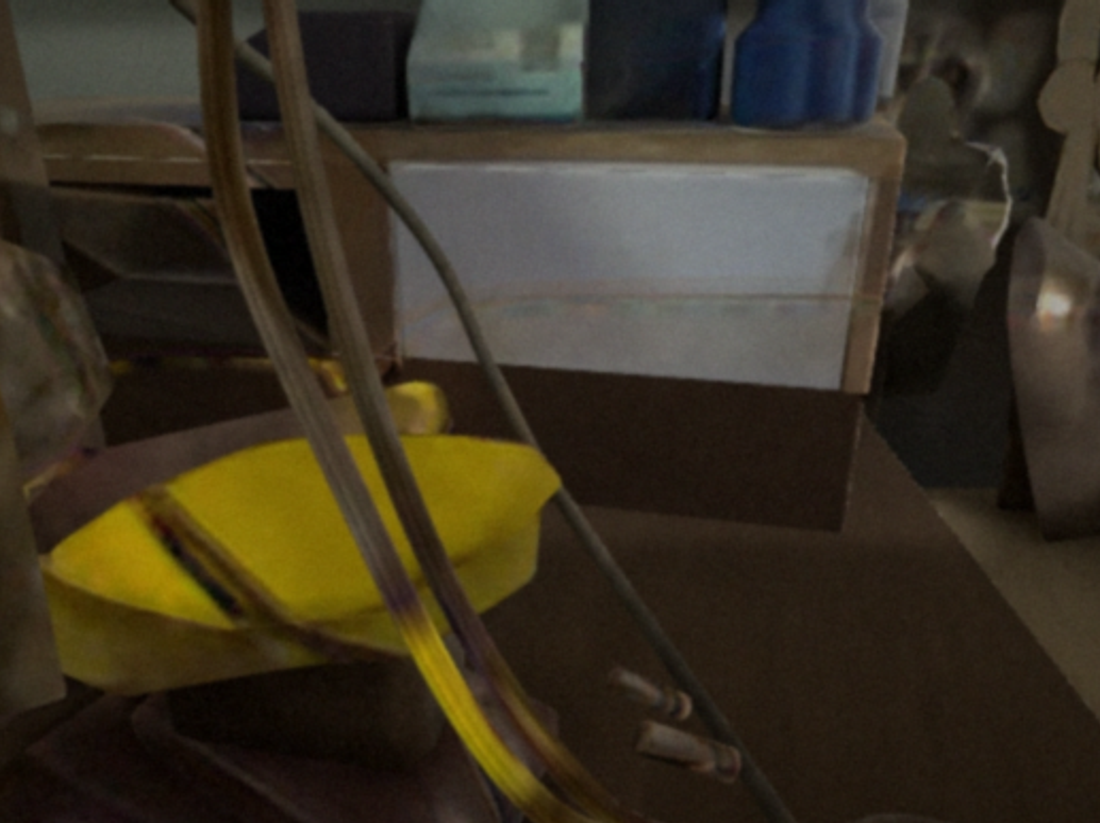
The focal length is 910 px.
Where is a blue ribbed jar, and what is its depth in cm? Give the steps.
Position in the image: (815, 90)
Edge pixels: (731, 65), (880, 65)
Span in the image = 880 - 731 = 149 px
Physical span: about 4.7 cm
Distance = focal length * physical span / span in the image = 910 * 4.7 / 149 = 28.7 cm
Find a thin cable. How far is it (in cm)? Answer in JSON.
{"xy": [611, 813], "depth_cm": 9.4}
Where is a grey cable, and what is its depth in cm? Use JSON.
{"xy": [711, 715], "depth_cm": 18.4}
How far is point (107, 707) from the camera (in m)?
0.243
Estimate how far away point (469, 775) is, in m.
0.209
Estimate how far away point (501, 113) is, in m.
0.319
